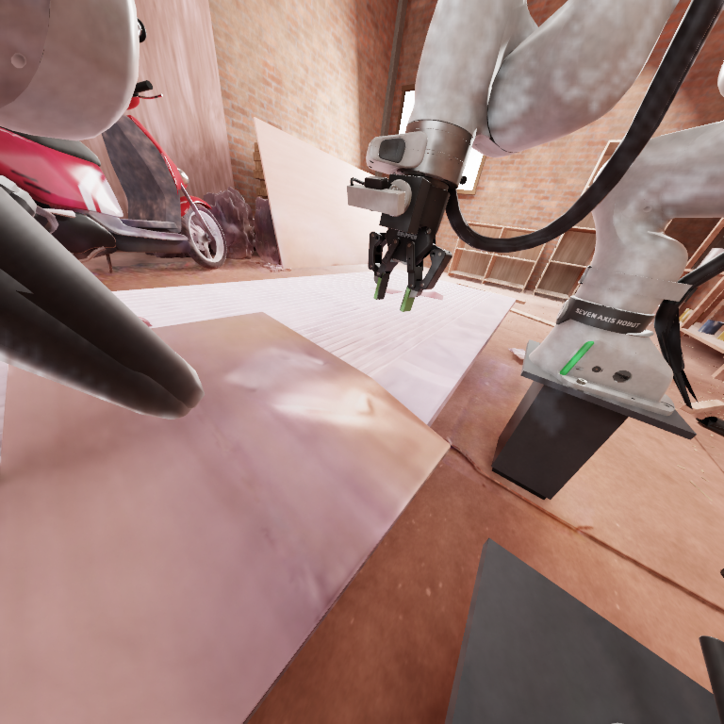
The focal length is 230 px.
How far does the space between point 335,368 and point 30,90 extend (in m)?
0.327

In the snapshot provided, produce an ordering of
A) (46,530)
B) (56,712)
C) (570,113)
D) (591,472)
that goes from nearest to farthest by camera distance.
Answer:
(56,712) < (46,530) < (570,113) < (591,472)

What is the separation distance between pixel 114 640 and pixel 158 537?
47 mm

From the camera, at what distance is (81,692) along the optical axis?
4.26 inches

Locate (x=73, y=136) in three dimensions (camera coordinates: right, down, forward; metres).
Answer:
(-0.124, -0.097, 0.101)

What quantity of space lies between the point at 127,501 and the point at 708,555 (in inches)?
41.16

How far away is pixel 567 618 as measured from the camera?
150 mm

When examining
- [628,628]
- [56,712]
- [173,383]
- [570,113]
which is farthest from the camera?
[628,628]

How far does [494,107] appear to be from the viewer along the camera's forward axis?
0.891 feet

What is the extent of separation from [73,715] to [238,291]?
0.729 m

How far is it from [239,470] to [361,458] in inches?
4.43

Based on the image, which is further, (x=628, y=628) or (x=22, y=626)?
(x=628, y=628)

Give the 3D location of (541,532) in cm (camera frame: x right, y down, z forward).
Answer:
(39.5, 37.5, 51.7)

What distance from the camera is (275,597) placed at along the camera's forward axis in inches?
5.67

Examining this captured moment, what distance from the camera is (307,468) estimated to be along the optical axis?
222mm

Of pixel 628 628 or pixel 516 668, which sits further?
pixel 628 628

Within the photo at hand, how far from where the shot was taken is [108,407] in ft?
0.817

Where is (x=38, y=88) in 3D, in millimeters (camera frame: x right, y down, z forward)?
(-109, -92, 79)

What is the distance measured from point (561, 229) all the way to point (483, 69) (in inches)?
8.06

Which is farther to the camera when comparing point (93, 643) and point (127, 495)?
point (127, 495)

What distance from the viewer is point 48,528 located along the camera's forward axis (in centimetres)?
15.7

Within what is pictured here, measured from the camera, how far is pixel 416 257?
0.355m

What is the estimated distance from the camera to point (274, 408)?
0.283 metres
